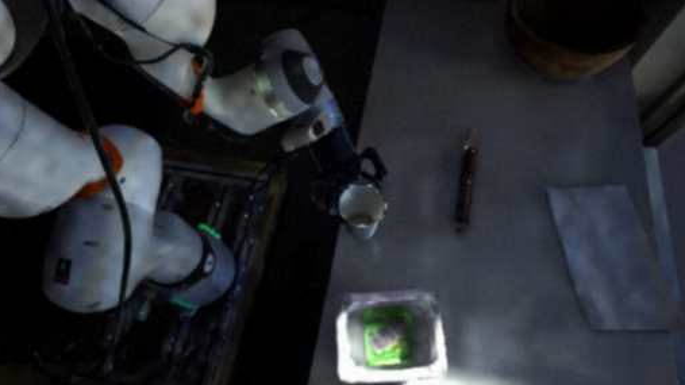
<question>Camera distance of the dark long stick located at (465, 177) in cm? Leave out the unit.</question>
<answer>87.6</answer>
<question>Estimate, in the real 3D scene, the distance from the green snack packet located at (369, 318) to the basket located at (351, 335). (in cm) Leave out the unit.</question>
<answer>4.7</answer>
<question>Find the depth of pixel (612, 79). (in cm) Leave out the unit.</question>
<answer>98.5</answer>
<question>How far off is the coffee cup located at (360, 197) from whoever took this picture in cm? Leave out the unit.</question>
<answer>77.9</answer>
<question>Is the camera more than 100 centimetres away from pixel (534, 250)?</question>
<answer>No</answer>
